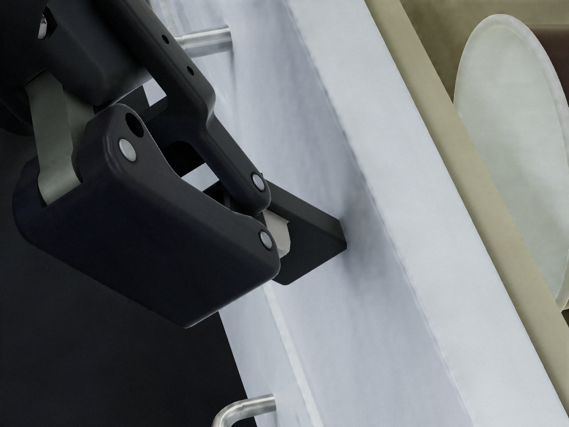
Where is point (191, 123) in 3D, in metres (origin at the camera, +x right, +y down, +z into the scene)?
(-0.020, -0.020, 0.435)

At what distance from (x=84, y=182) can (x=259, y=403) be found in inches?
18.78

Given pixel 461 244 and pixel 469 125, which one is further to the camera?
pixel 469 125

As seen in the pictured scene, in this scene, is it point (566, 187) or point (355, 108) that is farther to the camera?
point (566, 187)

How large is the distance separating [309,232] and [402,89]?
1.59 inches

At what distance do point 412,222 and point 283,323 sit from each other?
0.380 m

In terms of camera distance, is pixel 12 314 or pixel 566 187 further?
pixel 12 314

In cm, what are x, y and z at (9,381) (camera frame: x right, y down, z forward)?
(-15.8, 9.6, 113.3)

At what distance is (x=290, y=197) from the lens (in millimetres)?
464

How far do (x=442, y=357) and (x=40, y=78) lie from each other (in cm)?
10.2

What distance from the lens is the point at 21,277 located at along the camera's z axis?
3.917ft

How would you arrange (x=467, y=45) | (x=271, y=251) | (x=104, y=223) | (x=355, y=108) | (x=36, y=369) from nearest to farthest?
(x=104, y=223) → (x=271, y=251) → (x=355, y=108) → (x=467, y=45) → (x=36, y=369)

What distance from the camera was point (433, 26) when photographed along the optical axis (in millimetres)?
666

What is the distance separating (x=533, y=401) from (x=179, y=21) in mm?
340

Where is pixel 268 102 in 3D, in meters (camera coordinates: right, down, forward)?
(-0.004, -0.031, 0.548)

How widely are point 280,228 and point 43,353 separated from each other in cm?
71.0

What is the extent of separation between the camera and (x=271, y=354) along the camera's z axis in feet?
2.759

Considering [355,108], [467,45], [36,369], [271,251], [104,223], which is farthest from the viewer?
[36,369]

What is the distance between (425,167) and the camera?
0.443m

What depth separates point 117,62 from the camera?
16.62 inches

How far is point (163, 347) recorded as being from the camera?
1.147 meters

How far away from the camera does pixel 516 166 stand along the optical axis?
58.8 cm

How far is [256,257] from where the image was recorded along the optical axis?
423 mm
